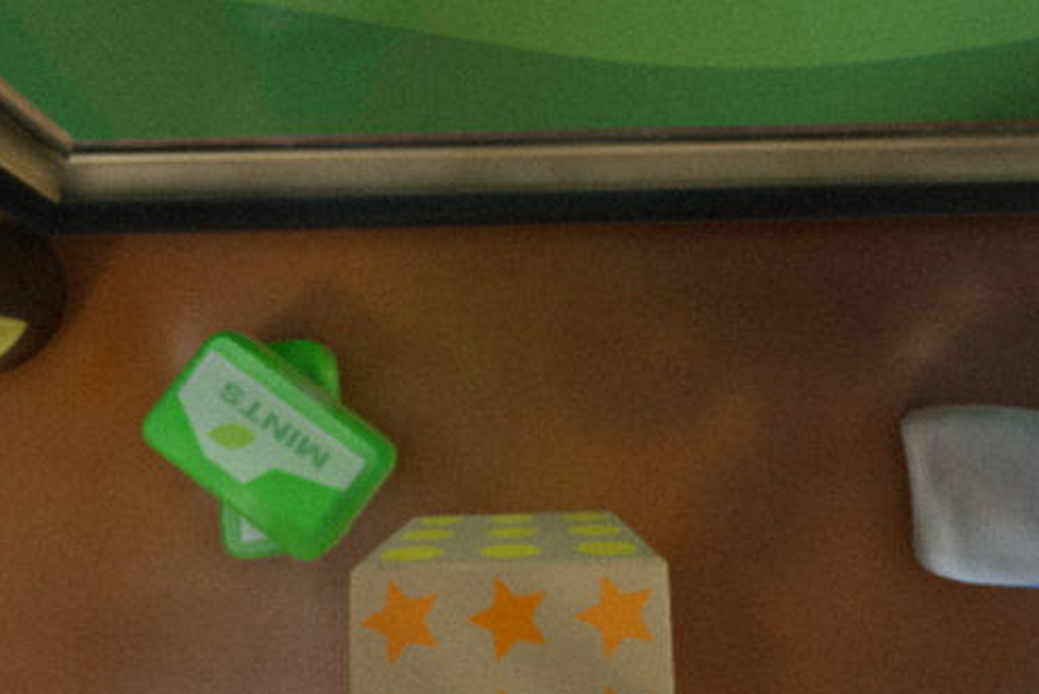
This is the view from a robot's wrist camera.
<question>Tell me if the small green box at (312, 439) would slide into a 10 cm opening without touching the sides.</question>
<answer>yes</answer>
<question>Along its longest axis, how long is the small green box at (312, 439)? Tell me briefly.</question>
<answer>It's about 8.4 cm long.</answer>
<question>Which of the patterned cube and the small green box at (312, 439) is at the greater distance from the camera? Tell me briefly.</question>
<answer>The small green box, by depth.</answer>
